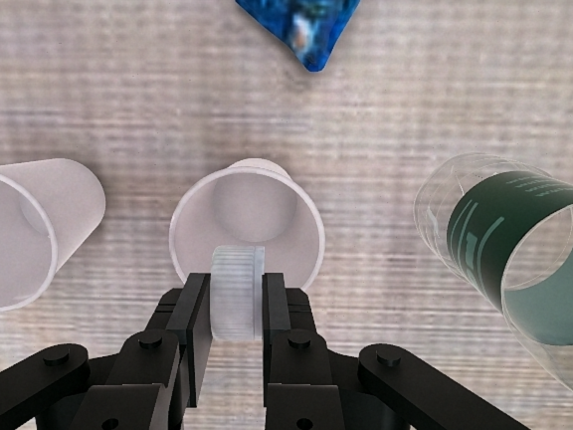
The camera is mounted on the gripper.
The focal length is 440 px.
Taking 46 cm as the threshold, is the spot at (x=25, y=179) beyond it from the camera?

No.

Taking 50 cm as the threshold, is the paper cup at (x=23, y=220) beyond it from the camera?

No.

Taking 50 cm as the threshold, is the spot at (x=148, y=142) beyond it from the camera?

No.

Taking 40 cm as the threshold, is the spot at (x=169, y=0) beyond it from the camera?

No.

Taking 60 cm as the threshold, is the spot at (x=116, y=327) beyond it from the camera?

No.

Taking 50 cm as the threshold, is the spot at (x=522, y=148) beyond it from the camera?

No.

